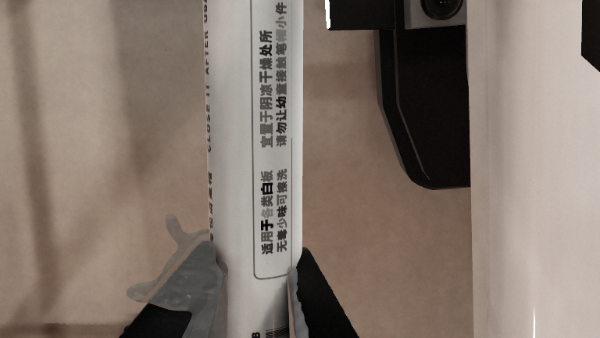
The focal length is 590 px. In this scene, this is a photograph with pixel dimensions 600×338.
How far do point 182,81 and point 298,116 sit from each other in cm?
86.4

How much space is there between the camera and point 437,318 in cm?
101.3

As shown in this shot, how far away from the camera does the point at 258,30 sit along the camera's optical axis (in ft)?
0.279

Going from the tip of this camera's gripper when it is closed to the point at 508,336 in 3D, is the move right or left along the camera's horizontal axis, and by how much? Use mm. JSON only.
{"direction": "right", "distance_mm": 94}

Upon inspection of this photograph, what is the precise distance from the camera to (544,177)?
0.724 ft

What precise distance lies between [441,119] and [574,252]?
1.948 ft

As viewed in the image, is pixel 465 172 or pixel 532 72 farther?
pixel 465 172

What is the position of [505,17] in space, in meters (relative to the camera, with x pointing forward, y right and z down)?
(0.216, 0.076, -0.056)

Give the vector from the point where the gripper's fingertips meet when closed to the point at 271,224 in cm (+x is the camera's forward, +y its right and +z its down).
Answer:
(-1.3, 0.3, -0.9)

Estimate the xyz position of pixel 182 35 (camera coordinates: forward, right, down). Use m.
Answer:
(0.910, -0.183, -0.207)

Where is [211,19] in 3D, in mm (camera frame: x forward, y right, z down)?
(87, -13, -22)

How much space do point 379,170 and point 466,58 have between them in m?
0.248

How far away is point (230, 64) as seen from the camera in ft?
0.283

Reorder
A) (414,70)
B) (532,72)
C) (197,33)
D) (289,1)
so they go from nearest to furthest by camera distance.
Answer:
(289,1) < (532,72) < (414,70) < (197,33)

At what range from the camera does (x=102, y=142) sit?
3.102 feet

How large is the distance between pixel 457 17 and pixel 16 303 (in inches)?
33.34

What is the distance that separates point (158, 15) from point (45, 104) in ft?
0.759

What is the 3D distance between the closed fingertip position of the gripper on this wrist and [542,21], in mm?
158

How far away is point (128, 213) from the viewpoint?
0.971 m

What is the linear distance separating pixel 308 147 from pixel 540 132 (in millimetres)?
735

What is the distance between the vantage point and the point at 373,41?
0.913 meters

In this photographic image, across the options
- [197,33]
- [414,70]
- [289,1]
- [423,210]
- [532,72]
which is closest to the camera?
[289,1]

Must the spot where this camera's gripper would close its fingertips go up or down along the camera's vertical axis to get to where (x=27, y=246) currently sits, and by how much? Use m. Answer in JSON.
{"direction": "down", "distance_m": 0.113}

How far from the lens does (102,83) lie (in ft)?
3.035

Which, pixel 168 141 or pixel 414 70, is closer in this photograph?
pixel 414 70

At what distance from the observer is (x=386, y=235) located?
3.217ft
